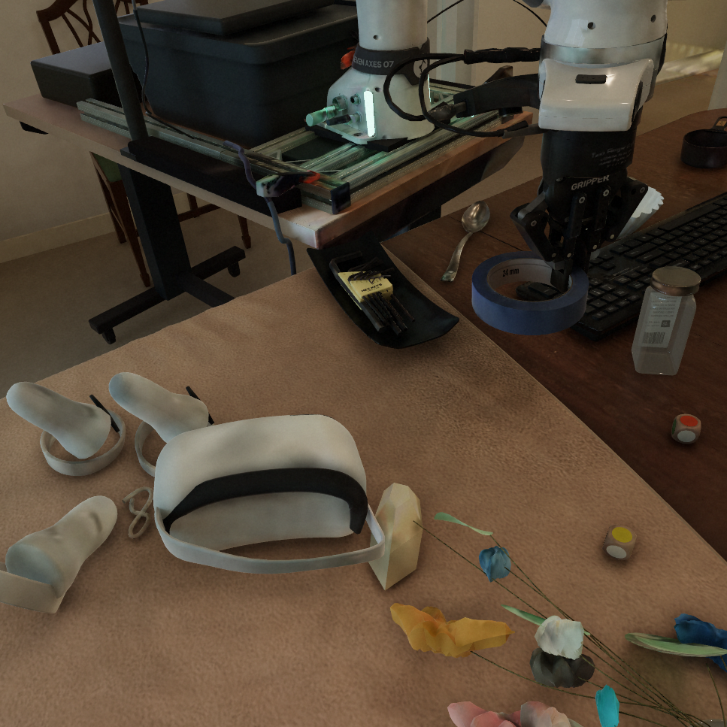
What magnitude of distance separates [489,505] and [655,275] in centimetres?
29.1

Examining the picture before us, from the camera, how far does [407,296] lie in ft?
2.667

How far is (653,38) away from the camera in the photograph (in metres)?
0.475

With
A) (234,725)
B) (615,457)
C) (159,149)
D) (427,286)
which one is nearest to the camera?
(234,725)

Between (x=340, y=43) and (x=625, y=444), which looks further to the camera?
(x=340, y=43)

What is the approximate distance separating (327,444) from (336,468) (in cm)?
2.3

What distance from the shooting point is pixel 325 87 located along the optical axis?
3.949 feet

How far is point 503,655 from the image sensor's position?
46.1 centimetres

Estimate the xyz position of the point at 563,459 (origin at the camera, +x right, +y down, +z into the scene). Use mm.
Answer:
(185, 89, 600)

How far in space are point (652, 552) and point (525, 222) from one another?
0.293m

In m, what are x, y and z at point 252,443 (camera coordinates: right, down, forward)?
(-0.092, 0.066, 0.518)

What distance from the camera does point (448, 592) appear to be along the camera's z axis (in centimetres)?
50.2

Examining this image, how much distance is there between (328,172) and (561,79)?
0.581 meters

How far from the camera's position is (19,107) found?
155.4 cm

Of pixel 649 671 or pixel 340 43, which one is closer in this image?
pixel 649 671

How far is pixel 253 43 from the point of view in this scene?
104.1cm

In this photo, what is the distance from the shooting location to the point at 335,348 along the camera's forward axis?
0.756 metres
